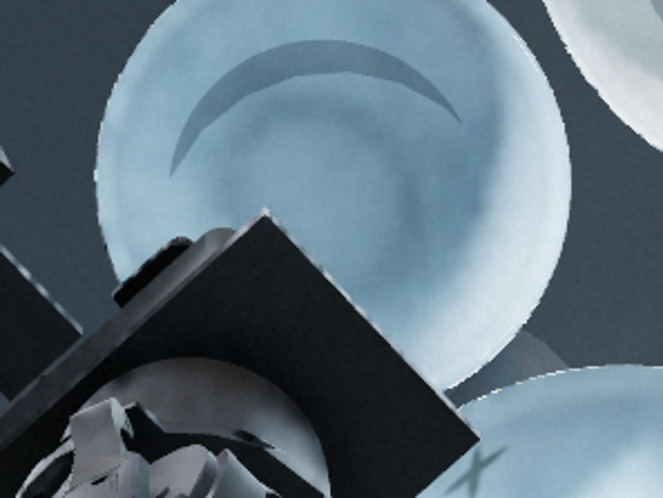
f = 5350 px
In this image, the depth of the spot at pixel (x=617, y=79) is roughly 1.2m.
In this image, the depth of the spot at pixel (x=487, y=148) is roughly 1.3m.
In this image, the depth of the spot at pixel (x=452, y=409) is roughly 1.1m.
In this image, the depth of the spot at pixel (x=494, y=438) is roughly 1.2m.
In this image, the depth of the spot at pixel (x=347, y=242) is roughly 1.3m.
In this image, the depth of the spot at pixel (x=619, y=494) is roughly 1.3m.
